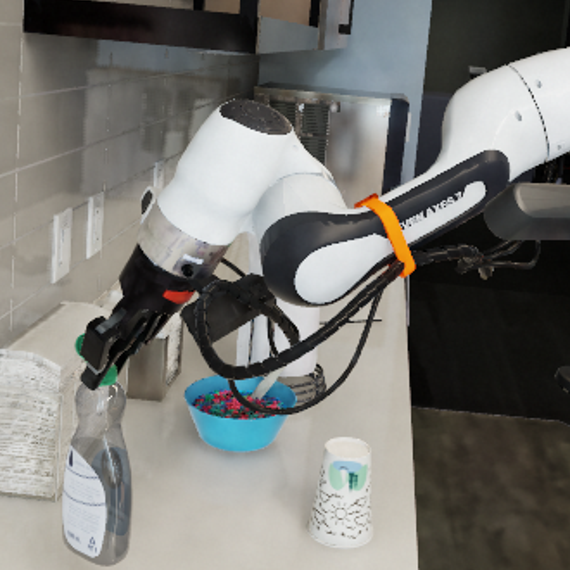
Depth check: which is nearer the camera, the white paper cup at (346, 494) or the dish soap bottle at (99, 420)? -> The dish soap bottle
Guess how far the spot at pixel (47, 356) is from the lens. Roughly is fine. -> 119 cm
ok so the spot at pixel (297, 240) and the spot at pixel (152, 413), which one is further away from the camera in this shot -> The spot at pixel (152, 413)
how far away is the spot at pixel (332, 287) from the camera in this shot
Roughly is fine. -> 82 cm
